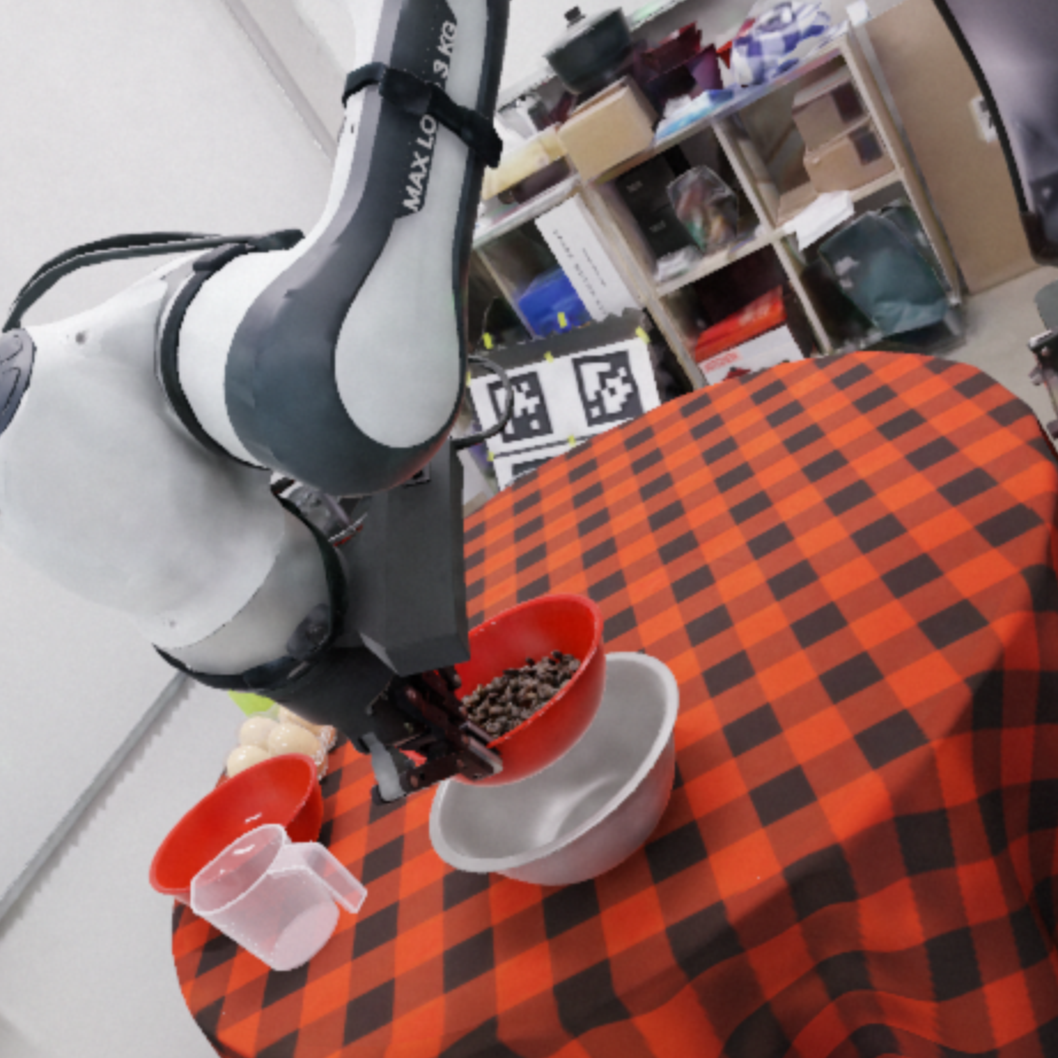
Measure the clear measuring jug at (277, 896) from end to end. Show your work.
True span ≈ 11.0 cm
Edges: (227, 846), (323, 943)
Span in the image = sqrt((323 - 227)^2 + (943 - 846)^2) = 136 px
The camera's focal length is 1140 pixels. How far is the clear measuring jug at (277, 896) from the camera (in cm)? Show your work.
Depth = focal length * true span / span in the image = 1140 * 11.0 / 136 = 92.2 cm
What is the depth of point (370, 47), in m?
0.465
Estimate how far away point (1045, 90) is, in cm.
147.5
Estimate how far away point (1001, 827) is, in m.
0.771
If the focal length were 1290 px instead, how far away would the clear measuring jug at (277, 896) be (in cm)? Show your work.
Depth = focal length * true span / span in the image = 1290 * 11.0 / 136 = 104.3 cm
